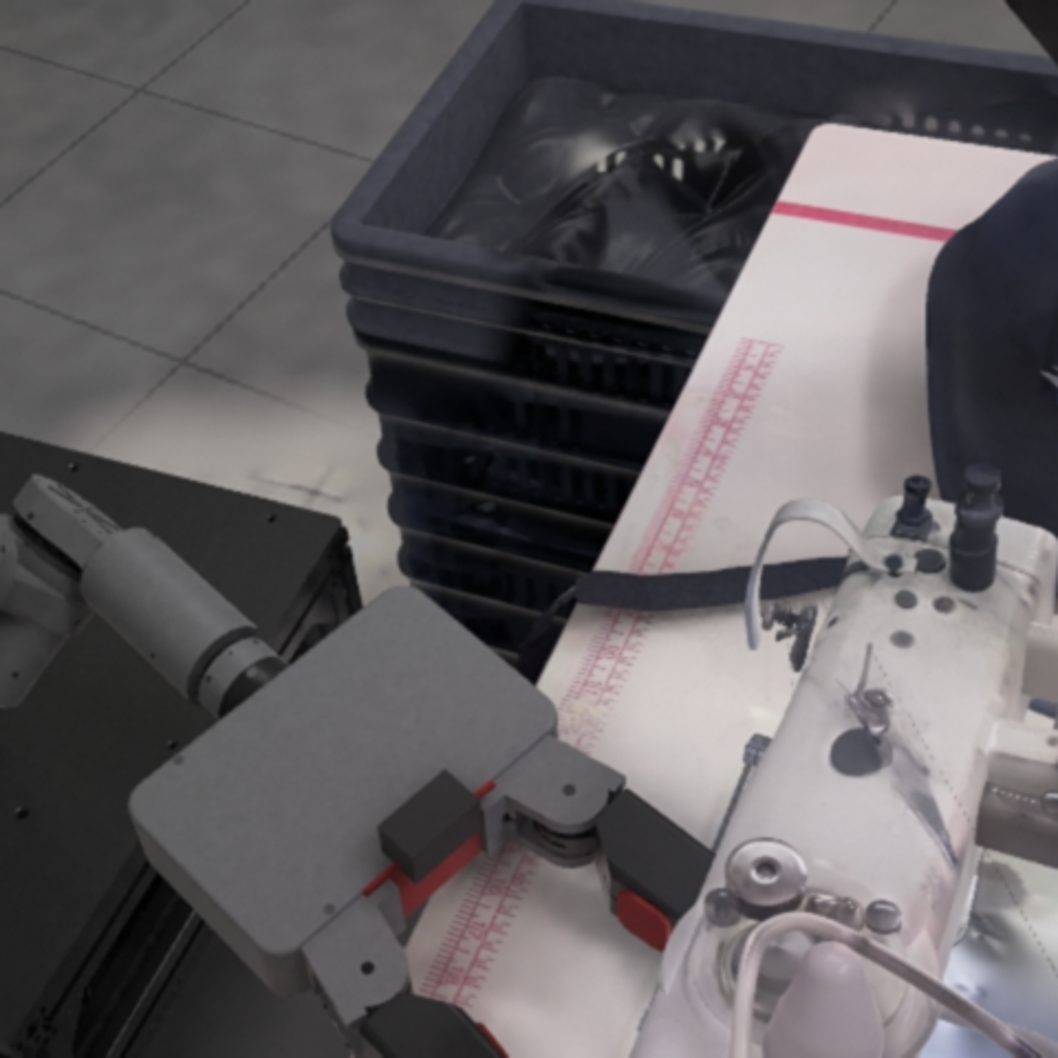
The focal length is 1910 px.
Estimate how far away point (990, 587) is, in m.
0.714
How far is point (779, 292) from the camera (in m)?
1.179
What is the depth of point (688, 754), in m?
0.946
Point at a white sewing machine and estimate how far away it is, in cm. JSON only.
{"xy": [951, 633], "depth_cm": 70.1}
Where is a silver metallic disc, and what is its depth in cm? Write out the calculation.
Location: (770, 878)
Edge pixels: (725, 879), (806, 879)
Size in the image = 806 − 725 = 81 px
Actual size ≈ 2.5 cm
Depth = focal length × actual size ÷ size in the image = 1910 × 2.5 ÷ 81 = 59.0 cm
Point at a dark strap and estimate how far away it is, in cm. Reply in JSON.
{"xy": [735, 580], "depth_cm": 101.0}
